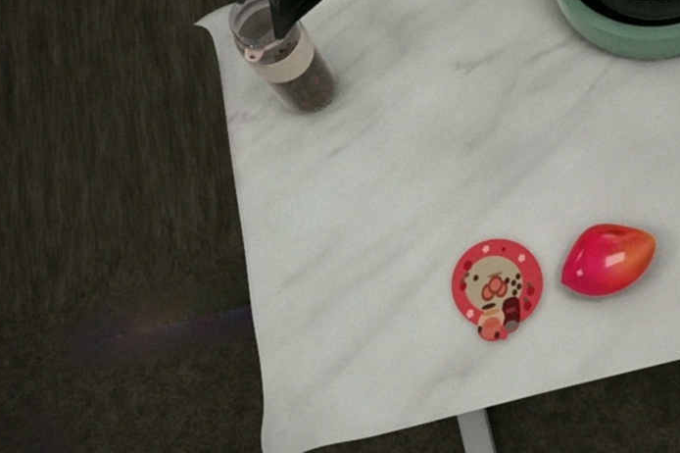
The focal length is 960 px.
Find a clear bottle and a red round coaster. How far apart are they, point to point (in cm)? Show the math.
Clear bottle: pixel (310, 73), depth ~ 120.4 cm
Red round coaster: pixel (486, 270), depth ~ 115.5 cm
Offset in the image plane ~ 32.8 cm
Depth offset = 120.4 - 115.5 = 4.9 cm
Total distance = sqrt(offset in the image plane**2 + depth offset**2) = sqrt(32.8**2 + 4.9**2) = 33.2 cm
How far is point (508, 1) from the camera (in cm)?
128.8
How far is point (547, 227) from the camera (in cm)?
116.3
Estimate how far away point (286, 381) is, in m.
1.158
